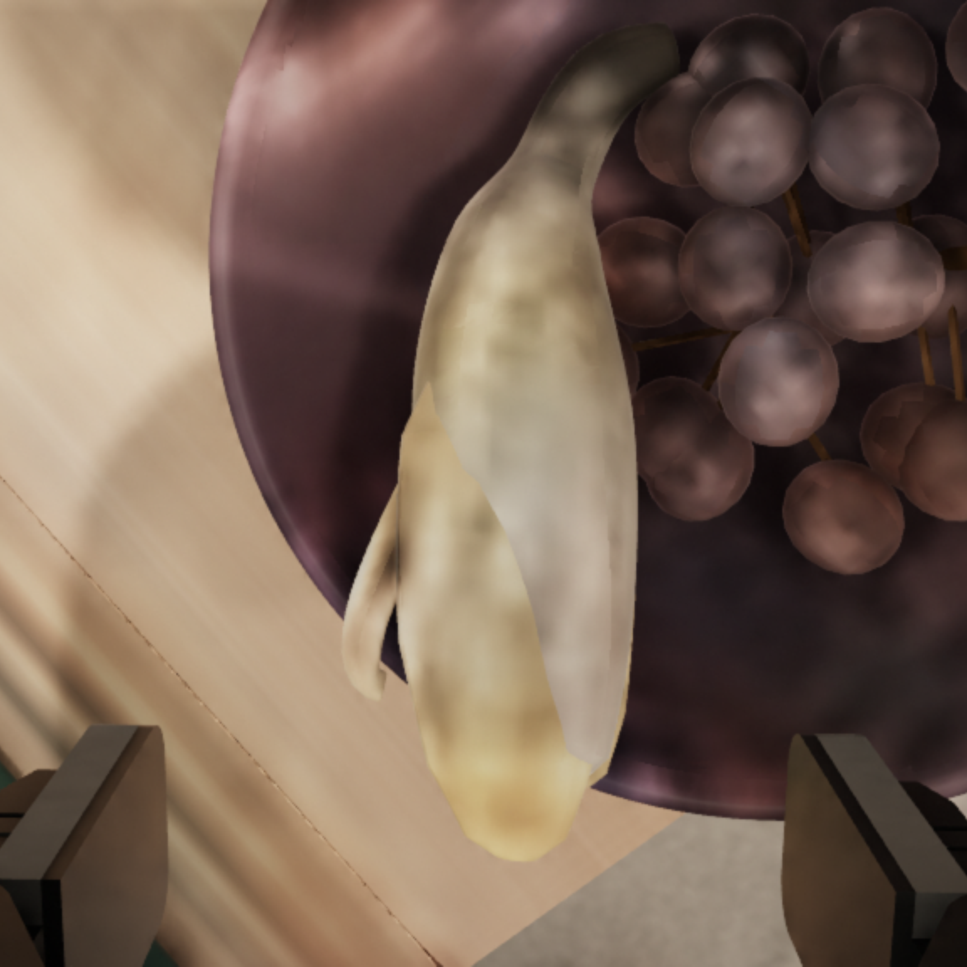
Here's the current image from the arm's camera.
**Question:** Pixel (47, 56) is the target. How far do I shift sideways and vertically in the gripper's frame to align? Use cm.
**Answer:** 8.2 cm to the left; 8.9 cm up

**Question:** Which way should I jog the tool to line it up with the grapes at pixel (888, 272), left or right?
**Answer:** right

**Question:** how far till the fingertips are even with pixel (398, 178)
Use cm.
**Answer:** roughly 10.1 cm

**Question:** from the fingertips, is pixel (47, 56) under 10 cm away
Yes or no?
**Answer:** no

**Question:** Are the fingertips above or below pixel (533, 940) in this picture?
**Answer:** above

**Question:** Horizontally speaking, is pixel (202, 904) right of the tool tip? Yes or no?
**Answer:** no

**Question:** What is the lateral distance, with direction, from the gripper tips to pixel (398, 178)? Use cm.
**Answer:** 1.3 cm to the left

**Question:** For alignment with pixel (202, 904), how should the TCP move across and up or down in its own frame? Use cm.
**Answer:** 5.8 cm to the left; 8.6 cm down

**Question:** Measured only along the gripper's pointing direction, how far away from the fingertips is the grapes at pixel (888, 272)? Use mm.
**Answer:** roughly 72 mm

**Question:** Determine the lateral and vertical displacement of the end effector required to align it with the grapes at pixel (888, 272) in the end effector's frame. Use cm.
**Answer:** 6.1 cm to the right; 5.3 cm up

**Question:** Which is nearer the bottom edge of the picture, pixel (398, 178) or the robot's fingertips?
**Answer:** the robot's fingertips

